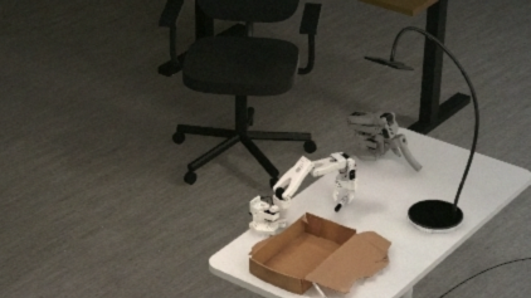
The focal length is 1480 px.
### What is the width of the brown cardboard box, in centimetres? Round it.
36 cm

